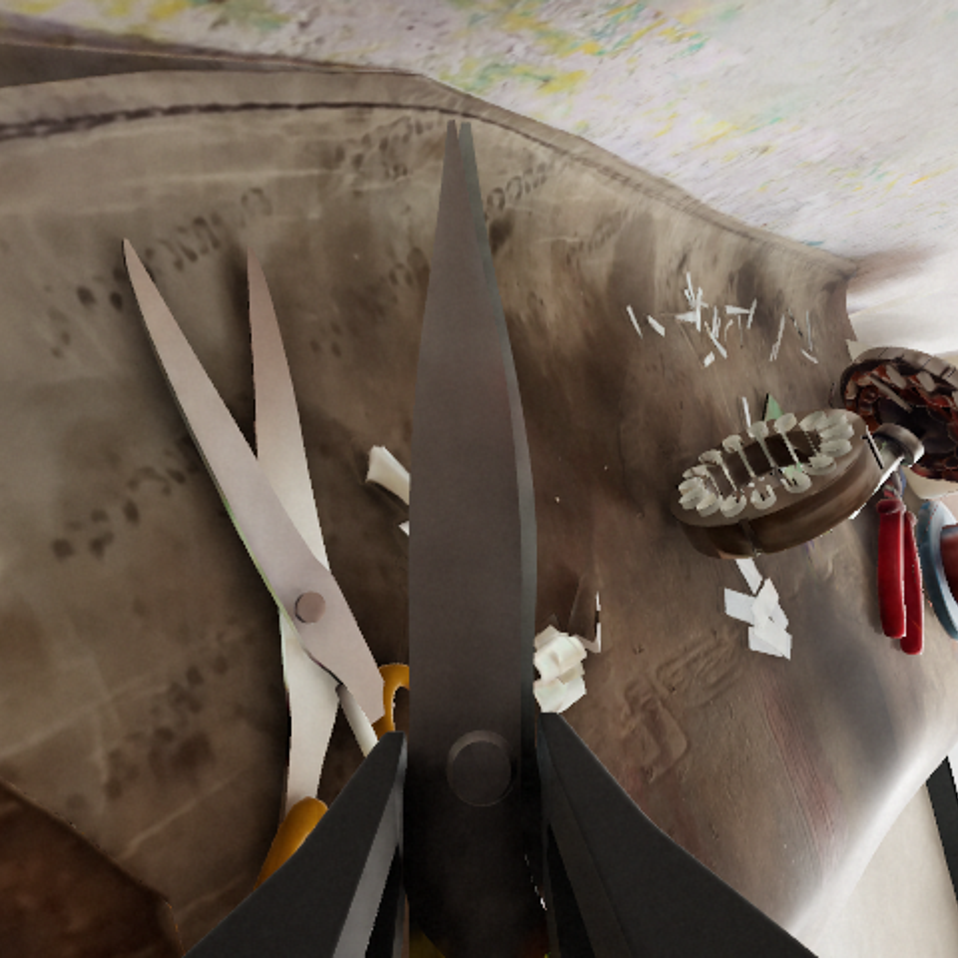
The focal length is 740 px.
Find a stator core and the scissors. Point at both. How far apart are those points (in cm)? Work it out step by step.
Stator core: at (817, 497), depth ≈ 30.8 cm
Scissors: at (456, 893), depth ≈ 10.1 cm
Offset in the image plane ≈ 15.2 cm
Depth offset = 30.8 - 10.1 = 20.7 cm
Total distance = √(offset in the image plane² + depth offset²) = √(15.2² + 20.7²) = 25.7 cm
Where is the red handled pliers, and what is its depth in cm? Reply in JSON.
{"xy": [899, 547], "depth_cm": 55.8}
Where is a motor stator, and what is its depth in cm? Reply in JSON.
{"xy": [917, 428], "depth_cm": 52.5}
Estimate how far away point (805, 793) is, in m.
0.404
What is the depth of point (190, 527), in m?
0.205
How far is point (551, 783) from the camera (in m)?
0.090
